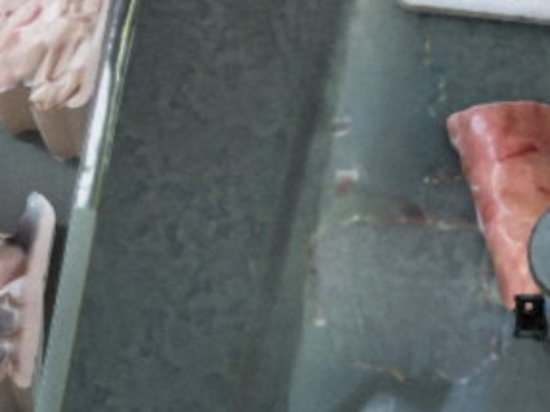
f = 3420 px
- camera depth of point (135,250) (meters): 2.16
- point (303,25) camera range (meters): 2.23
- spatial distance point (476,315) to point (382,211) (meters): 0.09
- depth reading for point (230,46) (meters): 2.22
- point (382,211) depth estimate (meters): 2.16
